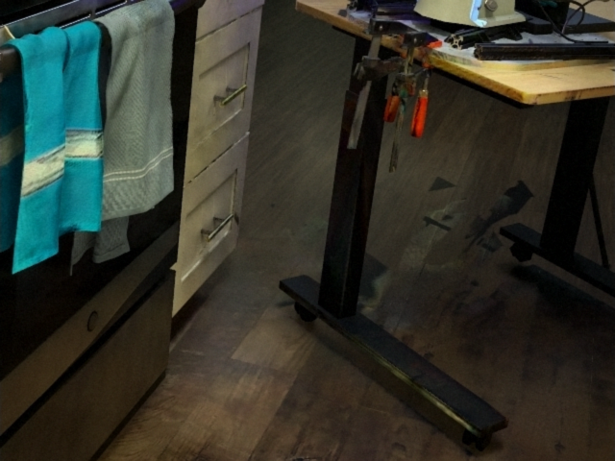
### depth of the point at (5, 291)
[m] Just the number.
1.47

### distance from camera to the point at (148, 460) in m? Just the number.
1.98

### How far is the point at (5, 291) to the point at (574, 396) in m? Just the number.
1.38

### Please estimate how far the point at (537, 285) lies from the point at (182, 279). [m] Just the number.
1.08

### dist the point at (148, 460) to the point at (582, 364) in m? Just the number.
1.08

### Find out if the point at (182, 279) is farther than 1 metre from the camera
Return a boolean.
true

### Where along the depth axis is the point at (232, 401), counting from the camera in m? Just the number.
2.20

